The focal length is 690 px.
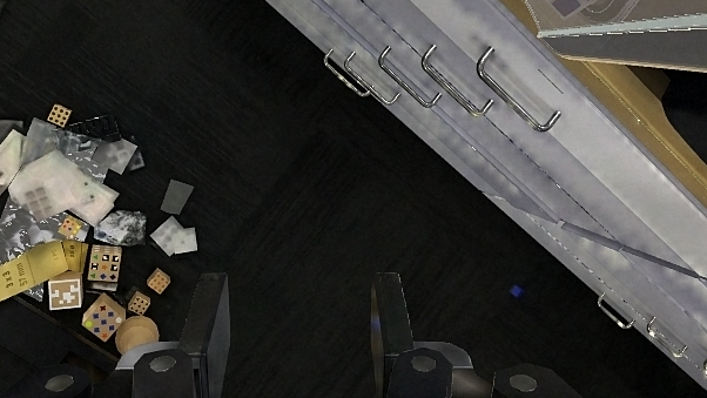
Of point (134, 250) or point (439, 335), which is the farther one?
point (439, 335)

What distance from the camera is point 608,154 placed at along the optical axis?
715 millimetres

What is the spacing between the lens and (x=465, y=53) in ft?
2.45

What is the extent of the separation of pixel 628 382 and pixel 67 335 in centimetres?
131.2

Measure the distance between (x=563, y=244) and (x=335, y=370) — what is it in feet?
1.80

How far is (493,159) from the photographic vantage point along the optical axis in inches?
43.12

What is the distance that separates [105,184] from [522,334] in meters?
0.99

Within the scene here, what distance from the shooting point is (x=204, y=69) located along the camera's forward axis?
51.31 inches

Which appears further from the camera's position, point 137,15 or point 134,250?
point 134,250

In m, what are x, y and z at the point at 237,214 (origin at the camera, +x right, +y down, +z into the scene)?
(-0.232, 0.028, 1.379)

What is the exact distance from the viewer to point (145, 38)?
4.125 feet

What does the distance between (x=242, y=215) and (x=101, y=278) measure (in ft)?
0.95

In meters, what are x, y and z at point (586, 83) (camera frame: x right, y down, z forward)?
(0.203, -0.102, 0.602)

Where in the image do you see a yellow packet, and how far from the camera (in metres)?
(34,258), 1.229 metres

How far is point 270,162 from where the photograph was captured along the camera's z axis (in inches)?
54.31

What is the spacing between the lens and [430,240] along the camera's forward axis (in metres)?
1.52

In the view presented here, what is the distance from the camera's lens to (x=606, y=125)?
649 mm
